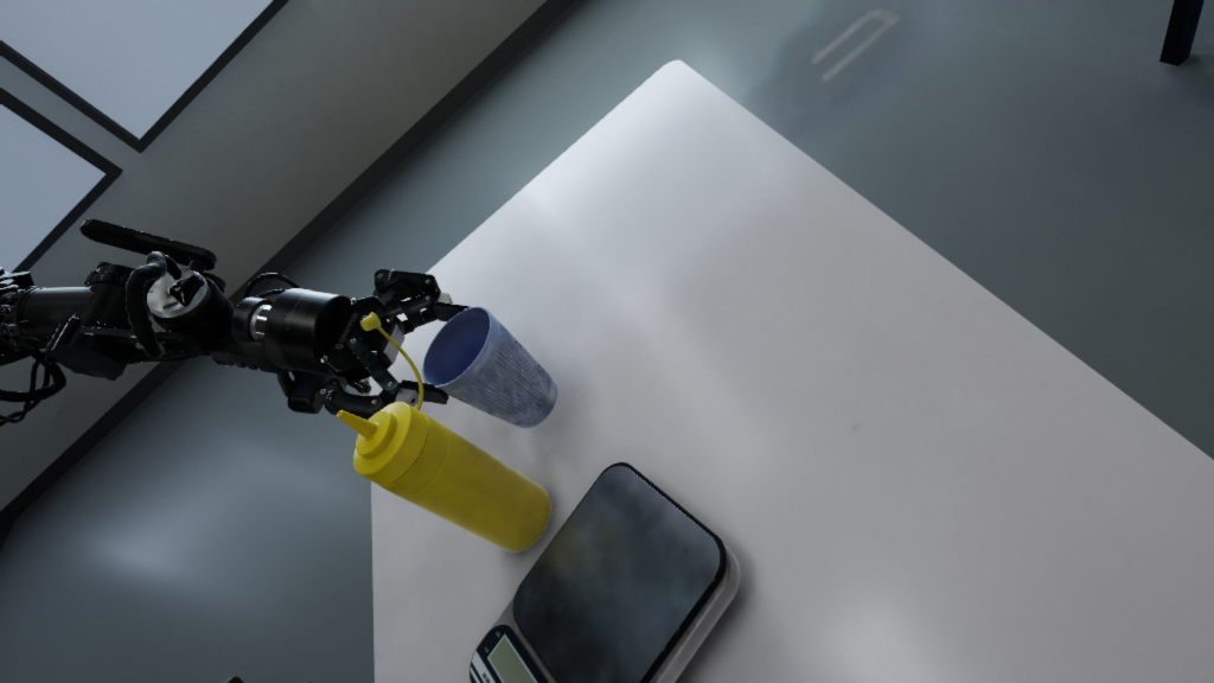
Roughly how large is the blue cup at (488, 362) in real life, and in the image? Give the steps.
Real size ≈ 12.4 cm
Edge pixels: (436, 335), (557, 398)
Apparent size = √((557 − 436)² + (398 − 335)²) = 136 px
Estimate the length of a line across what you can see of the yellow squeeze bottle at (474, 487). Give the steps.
Real size ≈ 6.1 cm
Edge pixels: (452, 522), (494, 456)
Apparent size = √((494 − 452)² + (522 − 456)²) = 78 px
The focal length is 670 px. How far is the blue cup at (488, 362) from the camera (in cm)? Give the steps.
Depth = focal length × real size ÷ apparent size = 670 × 12.4 ÷ 136 = 61.1 cm
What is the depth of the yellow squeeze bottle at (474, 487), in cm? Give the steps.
Depth = focal length × real size ÷ apparent size = 670 × 6.1 ÷ 78 = 52.4 cm
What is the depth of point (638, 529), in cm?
48.0
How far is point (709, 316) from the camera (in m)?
0.611
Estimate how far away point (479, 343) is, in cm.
63.0
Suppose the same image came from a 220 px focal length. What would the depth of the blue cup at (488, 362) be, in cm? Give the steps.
Depth = focal length × real size ÷ apparent size = 220 × 12.4 ÷ 136 = 20.1 cm
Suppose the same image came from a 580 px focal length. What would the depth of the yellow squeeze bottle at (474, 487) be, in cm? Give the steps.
Depth = focal length × real size ÷ apparent size = 580 × 6.1 ÷ 78 = 45.4 cm
